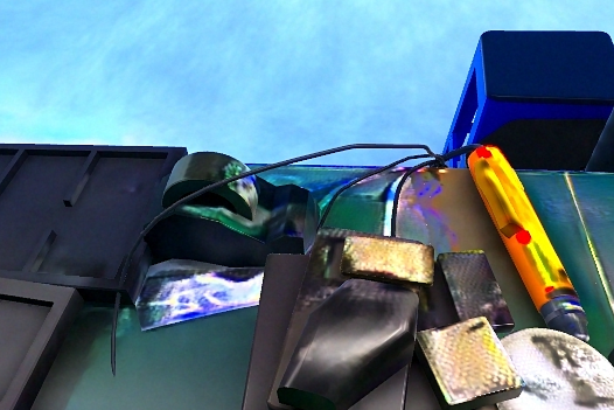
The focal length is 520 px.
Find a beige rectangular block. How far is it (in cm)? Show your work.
Pixel: (467, 355)
Edge pixels: (426, 375), (507, 354)
Apparent size = √((507 - 426)² + (375 - 354)²) = 84 px
Actual size ≈ 4.6 cm
Depth = focal length · actual size / apparent size = 520 · 4.6 / 84 = 28.5 cm
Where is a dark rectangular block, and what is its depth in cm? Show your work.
Pixel: (462, 290)
Edge pixels: (450, 301), (498, 284)
Apparent size = √((498 - 450)² + (301 - 284)²) = 51 px
Actual size ≈ 3.3 cm
Depth = focal length · actual size / apparent size = 520 · 3.3 / 51 = 33.6 cm
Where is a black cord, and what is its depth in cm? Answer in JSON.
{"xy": [397, 197], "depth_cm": 50.3}
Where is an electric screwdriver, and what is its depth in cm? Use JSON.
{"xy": [518, 233], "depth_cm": 42.7}
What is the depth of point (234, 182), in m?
0.430
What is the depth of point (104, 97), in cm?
202.6
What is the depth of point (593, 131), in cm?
99.1
